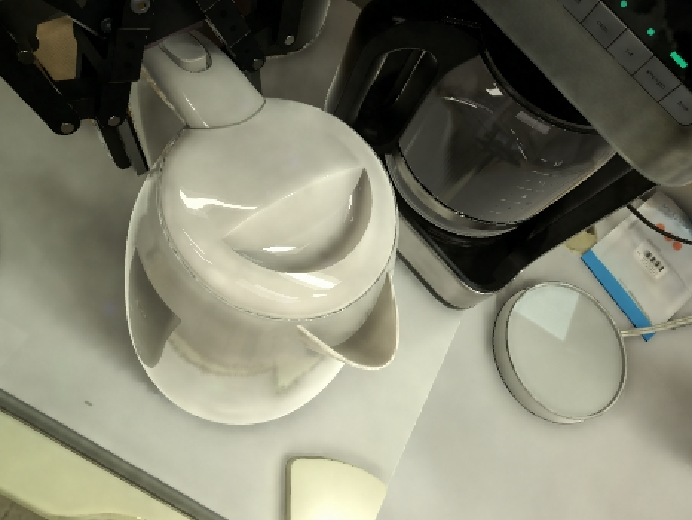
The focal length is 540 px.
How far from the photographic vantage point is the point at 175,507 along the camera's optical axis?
0.37m

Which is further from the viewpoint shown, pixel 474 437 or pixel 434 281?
pixel 474 437

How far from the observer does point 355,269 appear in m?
0.23

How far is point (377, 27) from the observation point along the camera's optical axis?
0.994 feet

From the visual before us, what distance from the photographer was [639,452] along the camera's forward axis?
0.61 m

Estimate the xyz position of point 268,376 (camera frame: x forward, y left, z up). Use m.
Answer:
(0.261, 0.038, -0.056)

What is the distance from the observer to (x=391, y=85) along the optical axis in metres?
0.44

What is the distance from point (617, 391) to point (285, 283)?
534 millimetres

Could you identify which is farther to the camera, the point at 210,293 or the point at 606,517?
the point at 606,517

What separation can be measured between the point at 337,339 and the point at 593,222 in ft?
0.73

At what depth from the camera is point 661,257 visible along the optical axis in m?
0.72

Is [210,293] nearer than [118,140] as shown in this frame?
Yes

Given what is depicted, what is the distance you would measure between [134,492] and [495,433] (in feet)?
1.22

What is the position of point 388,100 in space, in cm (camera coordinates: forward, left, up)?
(46.7, -3.7, 13.9)

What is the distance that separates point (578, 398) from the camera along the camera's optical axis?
1.941 feet

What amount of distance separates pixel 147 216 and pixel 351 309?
94 millimetres

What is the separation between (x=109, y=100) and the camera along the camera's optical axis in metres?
0.23
